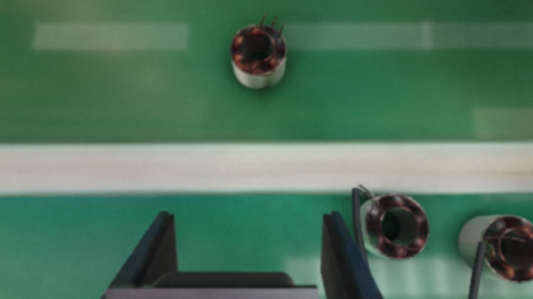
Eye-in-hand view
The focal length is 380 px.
Q: Across and up/down, how far is the stator seen at <410, 247> from where the TCP is pointing? In cm, please.
A: 10.7 cm to the right, then 5.9 cm down
Q: Give the fingertip-relative position of pixel <429, 117>, gripper frame. In cm, please.
A: 14.5 cm to the right, then 1.5 cm up, then 16.6 cm forward
Q: Which direction along the image's vertical axis must the gripper shift to point at the motor stator seen at <275, 64>?
A: Up
Q: Tell me the up/down offset of pixel <380, 45> relative to the end effector's line of sight in the wrist image. In cm, please.
A: 7.3 cm up
Q: The motor stator seen at <275, 64> is on the left or the right of the end effector?
A: Right
Q: Should the jaws be shifted right to match up with pixel <380, 45>?
A: Yes
